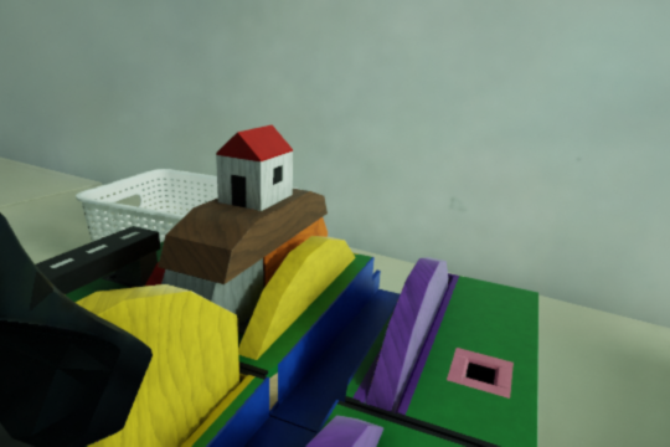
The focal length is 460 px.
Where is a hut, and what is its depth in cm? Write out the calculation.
Position in the image: (243, 183)
Edge pixels: (254, 128), (254, 209)
Span in the image = 209 - 128 = 81 px
Real span ≈ 3.8 cm
Depth = focal length × real span / span in the image = 460 × 3.8 / 81 = 21.6 cm
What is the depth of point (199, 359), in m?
0.15
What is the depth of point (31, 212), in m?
0.68
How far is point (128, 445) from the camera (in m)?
0.13
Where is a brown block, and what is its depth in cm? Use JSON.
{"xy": [223, 250], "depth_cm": 18.7}
